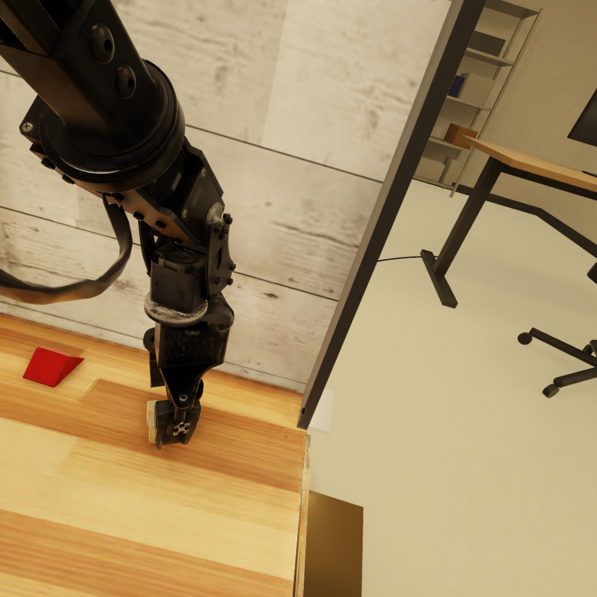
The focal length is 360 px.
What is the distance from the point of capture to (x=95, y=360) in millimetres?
351

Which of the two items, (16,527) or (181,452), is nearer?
(16,527)

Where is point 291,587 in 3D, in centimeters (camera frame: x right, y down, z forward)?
(-0.4, 19.2, 23.9)

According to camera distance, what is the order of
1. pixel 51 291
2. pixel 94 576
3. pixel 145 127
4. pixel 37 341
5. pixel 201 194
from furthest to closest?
pixel 37 341 > pixel 94 576 > pixel 201 194 > pixel 145 127 > pixel 51 291

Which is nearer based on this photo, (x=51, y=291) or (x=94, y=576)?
(x=51, y=291)

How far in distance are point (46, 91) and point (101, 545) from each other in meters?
0.26

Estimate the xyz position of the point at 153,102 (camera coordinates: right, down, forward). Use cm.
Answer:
(-4.9, -6.6, 12.2)

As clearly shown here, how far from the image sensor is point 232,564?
0.793 feet

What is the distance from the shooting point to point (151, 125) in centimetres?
12.1

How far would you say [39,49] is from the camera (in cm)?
8.6

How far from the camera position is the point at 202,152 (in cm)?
16.4

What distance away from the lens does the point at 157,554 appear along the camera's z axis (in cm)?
23.6

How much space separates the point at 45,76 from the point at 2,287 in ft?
0.19

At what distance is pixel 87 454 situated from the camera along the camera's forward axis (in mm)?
276

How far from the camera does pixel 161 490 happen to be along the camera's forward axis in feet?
0.88

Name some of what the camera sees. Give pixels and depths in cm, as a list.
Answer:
- red triangular block (38, 369): 31.7 cm

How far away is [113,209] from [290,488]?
249 millimetres

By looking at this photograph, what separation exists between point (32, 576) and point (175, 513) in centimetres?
8.3
